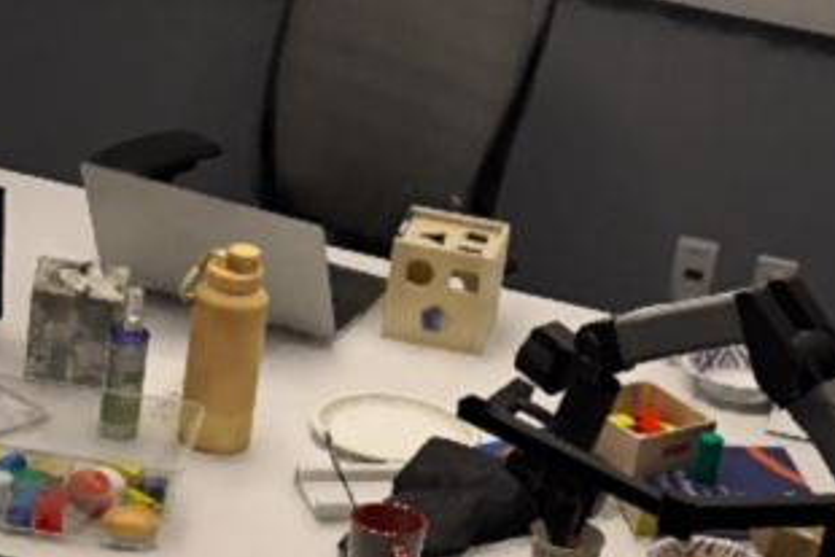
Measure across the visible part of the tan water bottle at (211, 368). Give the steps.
Real size ≈ 8.8 cm
Edge pixels: (186, 365), (258, 374)
Apparent size = √((258 - 186)² + (374 - 365)²) = 73 px
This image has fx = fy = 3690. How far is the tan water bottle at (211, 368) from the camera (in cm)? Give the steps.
Distance = focal length × real size / apparent size = 3690 × 8.8 / 73 = 444.8 cm
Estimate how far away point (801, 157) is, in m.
6.08
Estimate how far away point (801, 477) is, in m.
4.62
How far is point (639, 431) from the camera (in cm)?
454.1
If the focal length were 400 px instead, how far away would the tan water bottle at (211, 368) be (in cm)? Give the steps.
Distance = focal length × real size / apparent size = 400 × 8.8 / 73 = 48.2 cm
